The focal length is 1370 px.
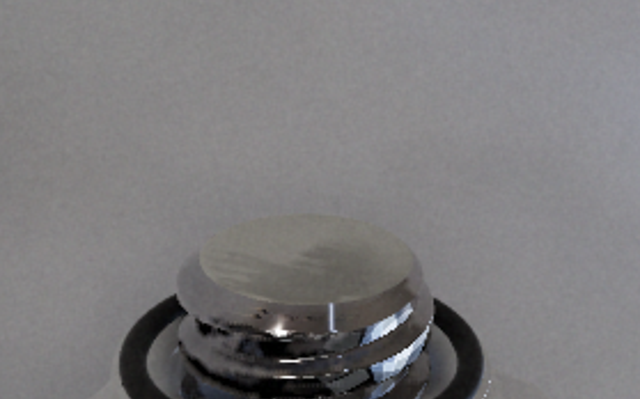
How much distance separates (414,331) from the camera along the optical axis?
0.413ft

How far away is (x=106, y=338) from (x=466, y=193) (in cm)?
5.3

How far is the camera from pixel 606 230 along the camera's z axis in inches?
8.08

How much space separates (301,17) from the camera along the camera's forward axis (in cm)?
17.2

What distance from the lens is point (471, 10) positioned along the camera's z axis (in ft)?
0.59

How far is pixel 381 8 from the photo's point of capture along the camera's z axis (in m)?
0.18

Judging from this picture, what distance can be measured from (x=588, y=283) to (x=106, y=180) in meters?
0.08

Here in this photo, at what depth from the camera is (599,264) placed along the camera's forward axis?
207 mm

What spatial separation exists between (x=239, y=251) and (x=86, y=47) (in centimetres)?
4.4

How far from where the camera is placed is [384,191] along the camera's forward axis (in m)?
0.19

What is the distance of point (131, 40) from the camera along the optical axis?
0.17 m

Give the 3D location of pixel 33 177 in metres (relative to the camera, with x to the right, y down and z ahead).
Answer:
(-0.034, -0.002, 0.166)

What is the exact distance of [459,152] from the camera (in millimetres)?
189

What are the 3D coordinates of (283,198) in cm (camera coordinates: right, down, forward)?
(-0.5, 0.0, 18.1)

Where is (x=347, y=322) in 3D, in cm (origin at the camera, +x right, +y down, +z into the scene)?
(0.2, 1.1, 12.0)
